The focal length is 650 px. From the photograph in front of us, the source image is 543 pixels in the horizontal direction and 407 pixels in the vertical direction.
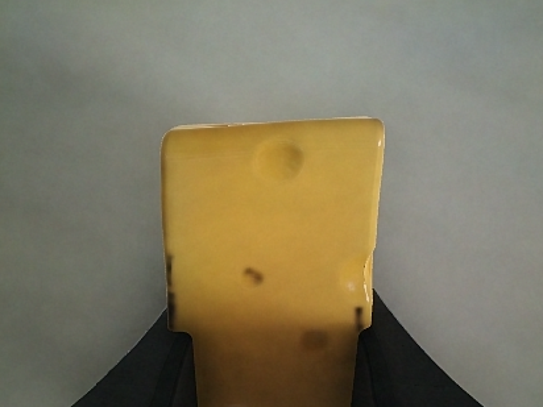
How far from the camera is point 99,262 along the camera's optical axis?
0.489 ft

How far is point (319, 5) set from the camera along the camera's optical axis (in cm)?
17.2

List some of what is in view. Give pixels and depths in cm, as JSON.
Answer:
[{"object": "yellow block", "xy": [243, 256], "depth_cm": 9.7}]

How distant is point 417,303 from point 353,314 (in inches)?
1.90

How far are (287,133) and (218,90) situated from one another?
79 millimetres

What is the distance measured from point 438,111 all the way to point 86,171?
88mm

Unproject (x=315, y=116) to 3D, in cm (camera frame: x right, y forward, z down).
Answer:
(1.1, 16.2, -2.2)

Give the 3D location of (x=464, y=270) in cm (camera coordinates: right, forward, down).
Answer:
(4.5, 14.9, 1.6)

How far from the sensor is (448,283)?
5.81 inches

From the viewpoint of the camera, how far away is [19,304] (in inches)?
5.74

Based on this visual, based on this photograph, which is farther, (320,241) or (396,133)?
(396,133)

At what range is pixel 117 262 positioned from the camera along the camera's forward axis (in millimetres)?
149

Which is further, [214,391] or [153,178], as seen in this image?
[153,178]

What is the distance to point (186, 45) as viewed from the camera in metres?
0.168

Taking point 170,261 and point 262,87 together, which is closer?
point 170,261

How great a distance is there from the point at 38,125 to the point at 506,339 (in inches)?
4.79

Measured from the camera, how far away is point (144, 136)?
0.160m

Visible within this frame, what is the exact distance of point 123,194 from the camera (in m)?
0.155
